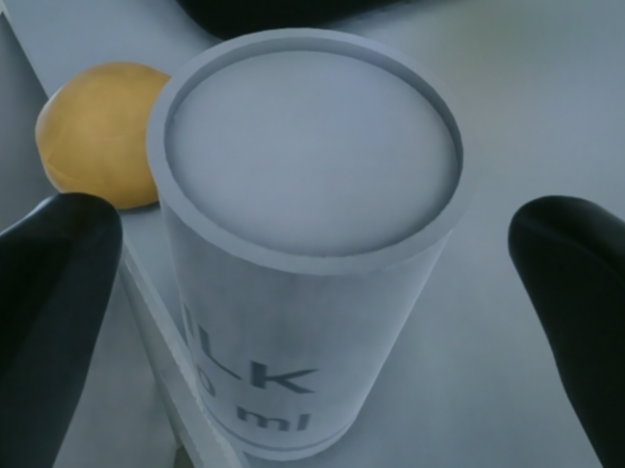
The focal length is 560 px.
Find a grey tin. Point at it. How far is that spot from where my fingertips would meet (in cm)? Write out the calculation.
Where the fingertips would meet: pixel (315, 215), depth ≈ 10.5 cm
Grey tin: pixel (292, 245), depth ≈ 7.4 cm
Forward = object depth - fingertip depth = 7.4 - 10.5 = -3.1 cm
Right of the fingertips ≈ -0.5 cm
Down from the fingertips ≈ 0.2 cm
Total distance = √(forward² + right² + down²) = √((-3.1)² + (-0.5)² + 0.2²) = 3.1 cm
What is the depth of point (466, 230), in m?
0.196
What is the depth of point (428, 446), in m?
0.151
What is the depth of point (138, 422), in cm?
70.0
